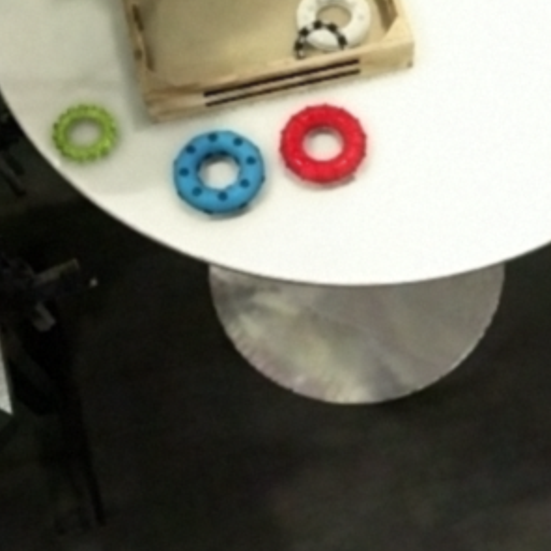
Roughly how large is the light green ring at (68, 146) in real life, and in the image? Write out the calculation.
Real size ≈ 6.8 cm
Edge pixels: (52, 133), (115, 133)
Size in pixels = 115 - 52 = 63 px
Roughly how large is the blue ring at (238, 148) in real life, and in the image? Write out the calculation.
Real size ≈ 9.7 cm
Edge pixels: (173, 172), (265, 172)
Size in pixels = 265 - 173 = 92 px
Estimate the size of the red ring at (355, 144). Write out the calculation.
Real size ≈ 9.3 cm
Edge pixels: (280, 139), (365, 148)
Size in pixels = sqrt((365 - 280)^2 + (148 - 139)^2) = 85 px
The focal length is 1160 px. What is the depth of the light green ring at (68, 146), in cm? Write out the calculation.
Depth = focal length * real size / size in pixels = 1160 * 6.8 / 63 = 125.2 cm
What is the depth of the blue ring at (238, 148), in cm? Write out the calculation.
Depth = focal length * real size / size in pixels = 1160 * 9.7 / 92 = 122.3 cm
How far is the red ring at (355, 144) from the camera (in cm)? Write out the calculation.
Depth = focal length * real size / size in pixels = 1160 * 9.3 / 85 = 126.9 cm
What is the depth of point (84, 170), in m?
1.260
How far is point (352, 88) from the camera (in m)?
1.307
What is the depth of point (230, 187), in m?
1.226
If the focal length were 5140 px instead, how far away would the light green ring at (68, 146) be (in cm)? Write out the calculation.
Depth = focal length * real size / size in pixels = 5140 * 6.8 / 63 = 554.8 cm
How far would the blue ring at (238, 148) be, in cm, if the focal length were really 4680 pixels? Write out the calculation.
Depth = focal length * real size / size in pixels = 4680 * 9.7 / 92 = 493.4 cm
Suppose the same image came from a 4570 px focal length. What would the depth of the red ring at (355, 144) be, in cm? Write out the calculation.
Depth = focal length * real size / size in pixels = 4570 * 9.3 / 85 = 500.0 cm
